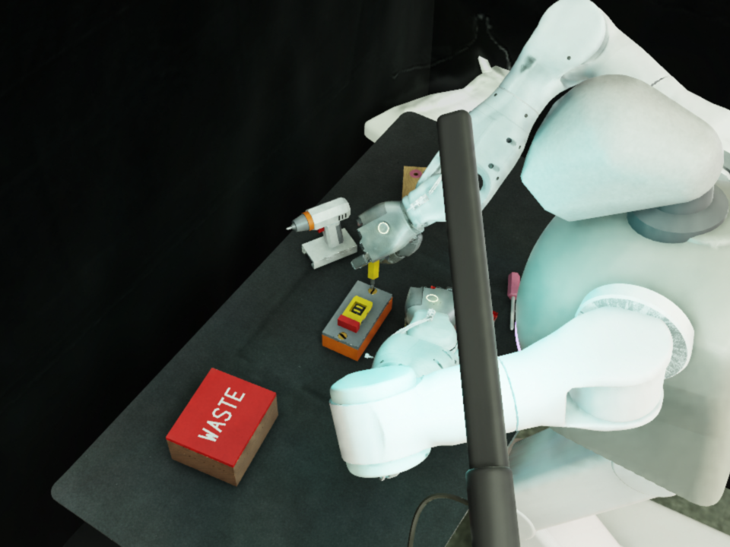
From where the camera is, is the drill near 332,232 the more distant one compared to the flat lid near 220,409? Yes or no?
yes

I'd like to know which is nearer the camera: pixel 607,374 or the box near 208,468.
pixel 607,374

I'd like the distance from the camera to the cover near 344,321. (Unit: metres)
1.64

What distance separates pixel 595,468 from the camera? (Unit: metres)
1.49

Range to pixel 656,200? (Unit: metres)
1.10

